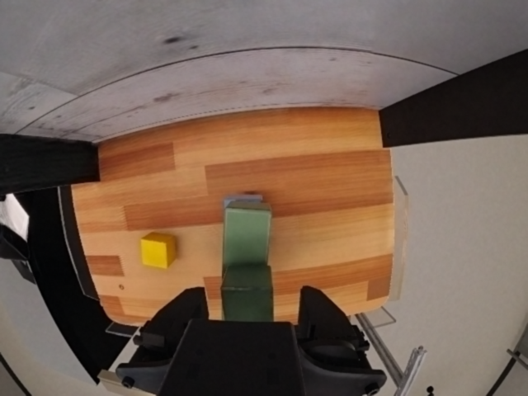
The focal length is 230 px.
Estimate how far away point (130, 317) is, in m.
0.247
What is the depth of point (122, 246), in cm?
23.3
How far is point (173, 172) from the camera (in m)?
0.222
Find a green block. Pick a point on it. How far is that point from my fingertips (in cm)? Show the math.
Where the fingertips would meet: pixel (253, 302), depth ≈ 12.1 cm
Green block: pixel (252, 238), depth ≈ 14.0 cm
Ahead = object depth − fingertip depth = 14.0 − 12.1 = 1.9 cm
Right of the fingertips ≈ -0.1 cm
Down from the fingertips ≈ -3.6 cm
Total distance = √(ahead² + right² + down²) = √(1.9² + (-0.1)² + (-3.6)²) = 4.1 cm
